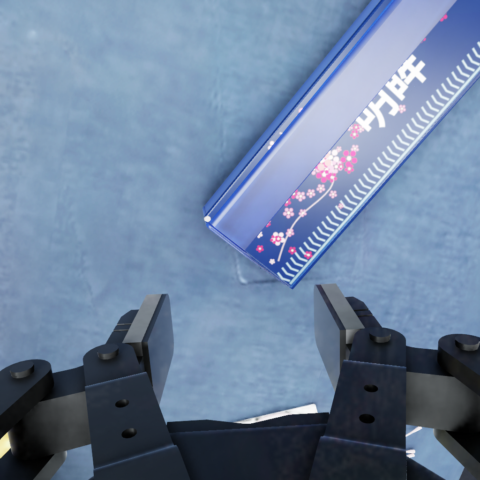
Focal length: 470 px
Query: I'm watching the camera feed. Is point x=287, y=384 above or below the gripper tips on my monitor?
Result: Below
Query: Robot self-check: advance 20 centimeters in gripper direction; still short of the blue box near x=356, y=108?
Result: No
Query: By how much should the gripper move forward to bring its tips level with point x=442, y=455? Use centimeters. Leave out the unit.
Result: 12.0
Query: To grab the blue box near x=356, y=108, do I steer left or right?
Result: right
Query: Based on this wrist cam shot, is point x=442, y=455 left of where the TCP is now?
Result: No
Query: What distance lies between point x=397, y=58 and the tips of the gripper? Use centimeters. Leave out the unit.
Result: 12.9
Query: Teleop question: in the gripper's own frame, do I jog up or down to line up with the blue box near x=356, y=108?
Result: up
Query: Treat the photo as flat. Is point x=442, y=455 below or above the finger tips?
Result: Below
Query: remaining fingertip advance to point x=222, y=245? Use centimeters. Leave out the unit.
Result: 9.8
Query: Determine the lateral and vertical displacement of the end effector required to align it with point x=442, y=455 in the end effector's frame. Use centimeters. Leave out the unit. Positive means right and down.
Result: (13.6, 15.5)
